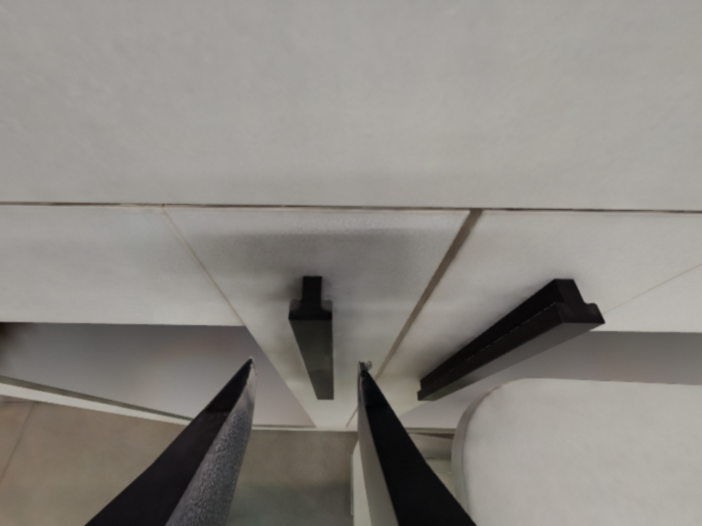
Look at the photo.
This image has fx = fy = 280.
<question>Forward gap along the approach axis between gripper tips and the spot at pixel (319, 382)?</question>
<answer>It's 2.7 centimeters.</answer>
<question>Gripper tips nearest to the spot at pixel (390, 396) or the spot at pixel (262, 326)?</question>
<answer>It's the spot at pixel (262, 326) that's closer.</answer>
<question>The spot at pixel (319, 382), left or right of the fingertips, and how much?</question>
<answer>Roughly 0.3 centimeters right.</answer>
